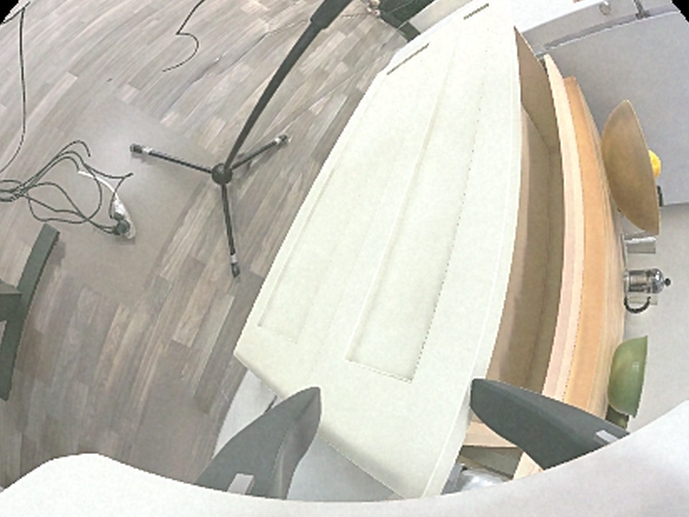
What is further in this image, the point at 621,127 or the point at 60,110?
the point at 60,110

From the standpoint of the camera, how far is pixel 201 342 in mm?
808

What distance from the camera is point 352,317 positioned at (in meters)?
0.249

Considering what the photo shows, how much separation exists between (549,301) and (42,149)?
1.469m

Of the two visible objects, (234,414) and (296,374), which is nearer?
(296,374)

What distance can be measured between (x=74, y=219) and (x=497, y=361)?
1107mm

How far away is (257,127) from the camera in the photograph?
3.183 feet

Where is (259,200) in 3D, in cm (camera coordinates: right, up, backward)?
(-28.5, 19.6, -95.5)

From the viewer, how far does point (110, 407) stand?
612 mm

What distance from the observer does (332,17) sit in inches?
11.58

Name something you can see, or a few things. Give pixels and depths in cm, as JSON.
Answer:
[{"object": "fruit bowl", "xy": [628, 192], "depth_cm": 39.5}, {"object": "green bowl", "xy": [628, 354], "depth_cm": 33.2}]

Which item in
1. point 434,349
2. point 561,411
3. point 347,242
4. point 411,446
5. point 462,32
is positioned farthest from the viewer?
point 462,32

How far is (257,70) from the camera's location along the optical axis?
981mm

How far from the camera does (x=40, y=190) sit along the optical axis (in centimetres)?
54.3

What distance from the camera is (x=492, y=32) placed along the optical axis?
0.316 meters

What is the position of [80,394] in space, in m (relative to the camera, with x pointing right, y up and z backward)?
(-0.793, -0.387, -0.563)

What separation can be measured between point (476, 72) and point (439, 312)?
1.095 feet

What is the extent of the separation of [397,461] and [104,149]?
1.057 metres
